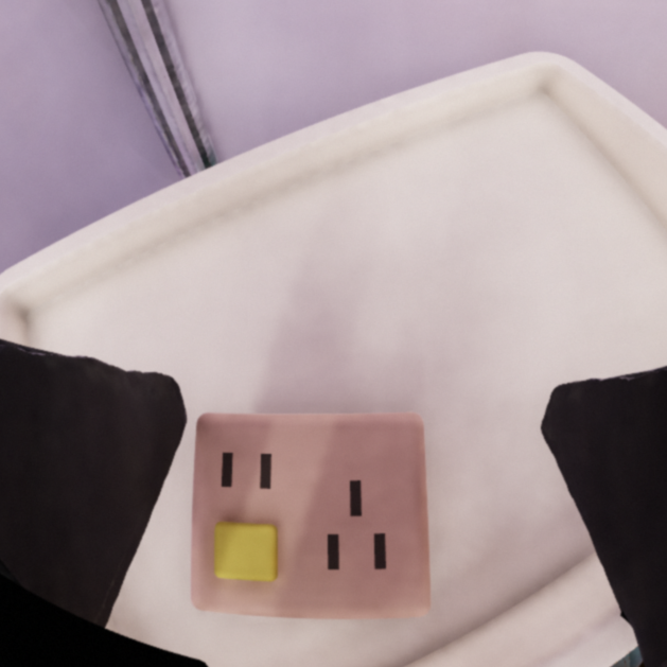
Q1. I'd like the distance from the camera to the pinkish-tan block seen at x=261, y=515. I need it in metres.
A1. That's 0.109 m.

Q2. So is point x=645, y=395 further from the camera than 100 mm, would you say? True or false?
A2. False.

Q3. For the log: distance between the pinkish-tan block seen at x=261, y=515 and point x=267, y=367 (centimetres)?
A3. About 6.4 cm, straight-line.

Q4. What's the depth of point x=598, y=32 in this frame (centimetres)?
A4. 20.2 cm, roughly.

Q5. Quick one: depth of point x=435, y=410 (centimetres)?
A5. Somewhere near 15.7 cm.

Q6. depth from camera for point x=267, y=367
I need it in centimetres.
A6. Roughly 16.6 cm.

